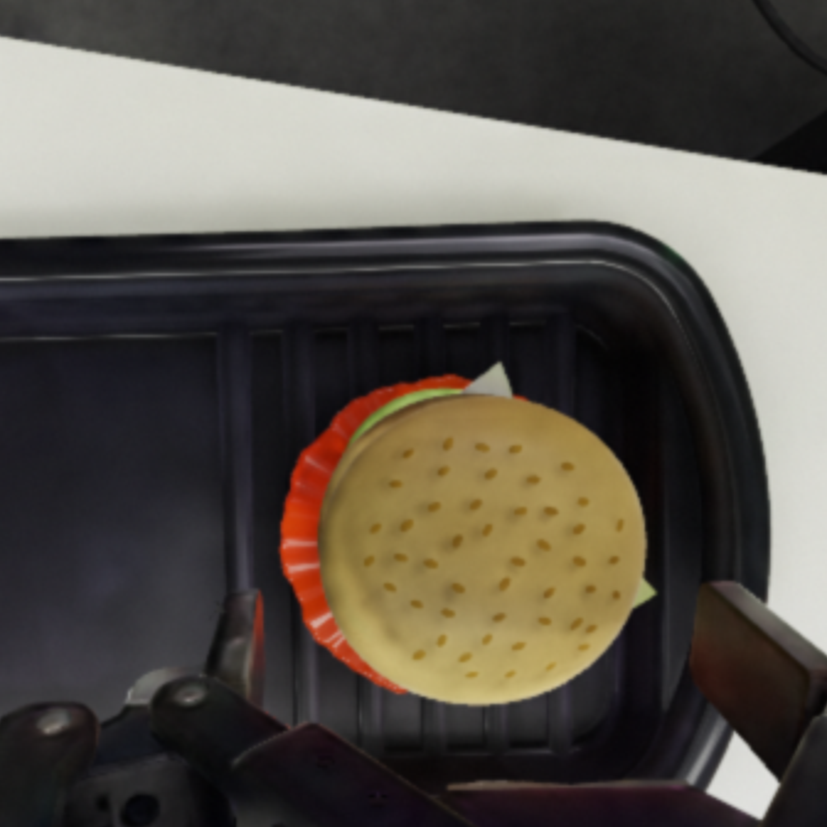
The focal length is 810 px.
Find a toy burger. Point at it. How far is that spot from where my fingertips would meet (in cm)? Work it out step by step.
Where the fingertips would meet: at (465, 601), depth ≈ 17.4 cm
Toy burger: at (427, 491), depth ≈ 15.5 cm
Ahead = object depth − fingertip depth = 15.5 − 17.4 = -1.9 cm
Right of the fingertips ≈ -1.1 cm
Down from the fingertips ≈ -2.4 cm
Distance = √(ahead² + right² + down²) = √((-1.9)² + (-1.1)² + (-2.4)²) = 3.3 cm
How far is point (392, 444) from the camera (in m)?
0.160
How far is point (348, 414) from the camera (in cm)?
19.7
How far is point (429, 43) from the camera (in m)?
0.973
